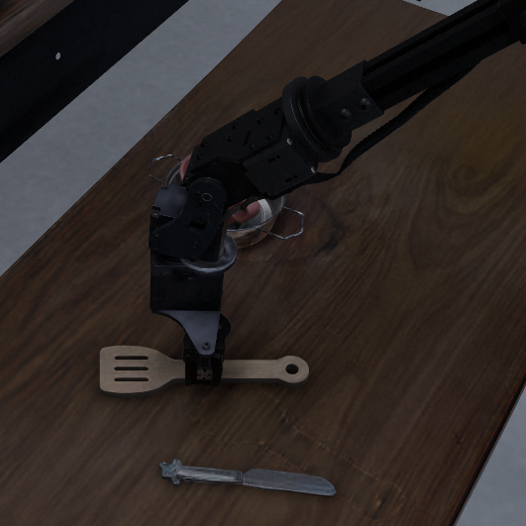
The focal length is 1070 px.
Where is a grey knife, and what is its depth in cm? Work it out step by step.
Pixel: (281, 484)
Edge pixels: (161, 471), (331, 483)
Span in pixels = √((331 − 161)² + (483 − 471)²) = 170 px
Actual span ≈ 11.6 cm
Depth = focal length × actual span ÷ span in pixels = 1070 × 11.6 ÷ 170 = 73.0 cm
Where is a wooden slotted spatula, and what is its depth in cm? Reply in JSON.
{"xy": [139, 374], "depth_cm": 77.7}
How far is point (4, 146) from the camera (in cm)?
110.2
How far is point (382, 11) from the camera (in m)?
1.126
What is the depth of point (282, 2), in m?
1.128
